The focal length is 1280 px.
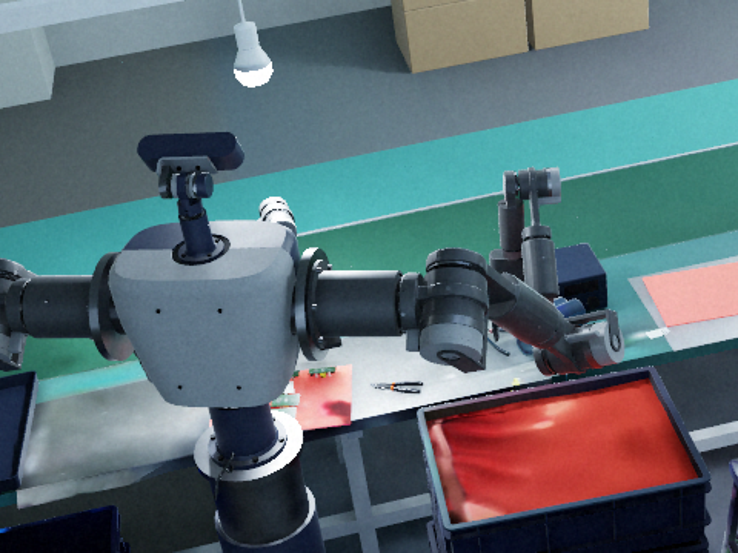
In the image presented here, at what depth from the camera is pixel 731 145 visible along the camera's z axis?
10.595ft

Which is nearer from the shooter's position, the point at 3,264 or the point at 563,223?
the point at 3,264

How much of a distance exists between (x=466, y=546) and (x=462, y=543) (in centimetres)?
1.1

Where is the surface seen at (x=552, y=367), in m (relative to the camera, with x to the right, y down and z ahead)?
(0.320, 0.159, 2.215)

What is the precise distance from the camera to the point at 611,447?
7.290 ft

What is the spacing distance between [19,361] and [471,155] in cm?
157.7

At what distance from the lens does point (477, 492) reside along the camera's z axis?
2.180 metres

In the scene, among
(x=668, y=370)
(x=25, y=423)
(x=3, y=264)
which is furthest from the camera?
(x=668, y=370)

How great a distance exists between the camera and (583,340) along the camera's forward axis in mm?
2168

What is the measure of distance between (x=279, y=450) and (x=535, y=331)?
47.3 cm

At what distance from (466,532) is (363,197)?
132.9cm

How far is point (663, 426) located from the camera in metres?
2.252

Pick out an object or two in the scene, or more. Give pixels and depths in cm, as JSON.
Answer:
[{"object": "plastic bin", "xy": [638, 509], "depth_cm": 211.8}, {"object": "red mat", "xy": [332, 397], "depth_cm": 256.5}]

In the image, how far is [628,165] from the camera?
3213mm

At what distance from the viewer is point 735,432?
314.7 centimetres

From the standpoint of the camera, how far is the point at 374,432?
3.628m

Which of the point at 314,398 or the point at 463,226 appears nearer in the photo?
the point at 314,398

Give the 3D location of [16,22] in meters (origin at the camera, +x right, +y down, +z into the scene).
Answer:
(-0.627, -0.452, 2.291)
